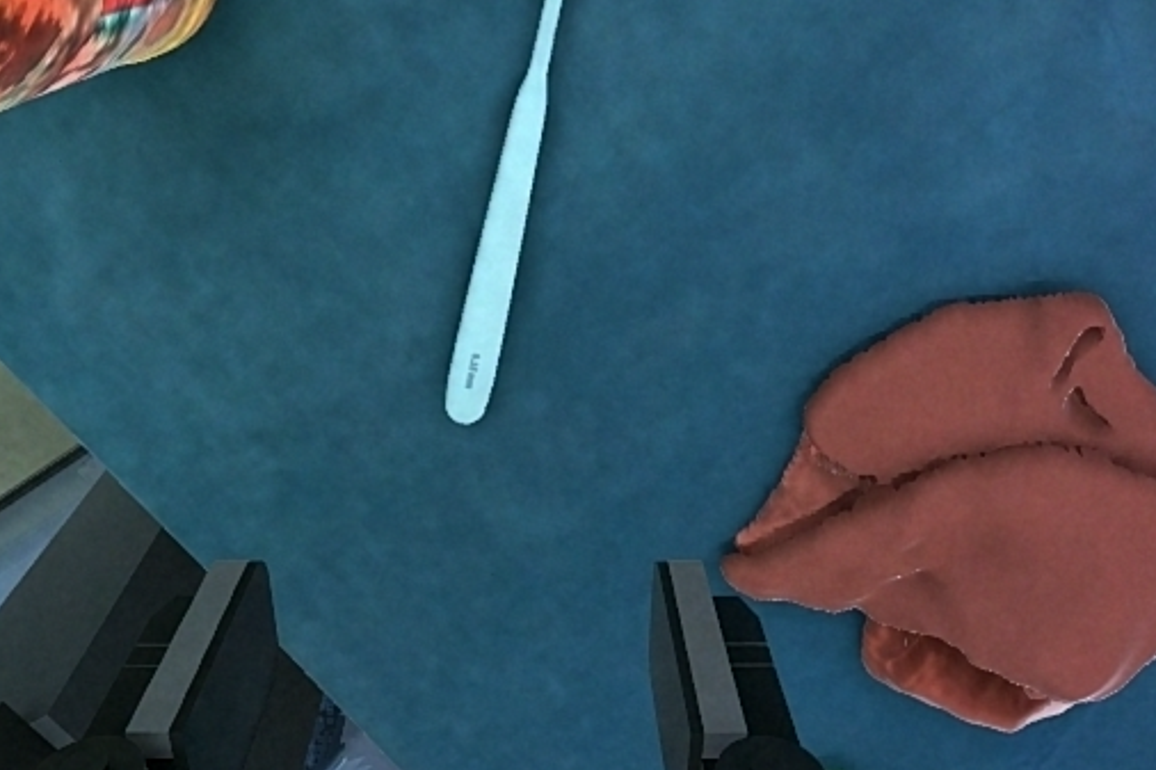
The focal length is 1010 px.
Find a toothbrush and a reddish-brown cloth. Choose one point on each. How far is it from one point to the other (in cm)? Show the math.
Toothbrush: pixel (464, 405), depth ≈ 34.4 cm
Reddish-brown cloth: pixel (905, 453), depth ≈ 34.1 cm
Gap across the image ≈ 15.0 cm
Depth gap = 34.4 − 34.1 = 0.3 cm
Distance = √(gap across the image² + depth gap²) = √(15.0² + 0.3²) = 15.0 cm
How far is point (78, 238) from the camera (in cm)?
32.5
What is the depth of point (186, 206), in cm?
32.1
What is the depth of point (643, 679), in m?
0.404
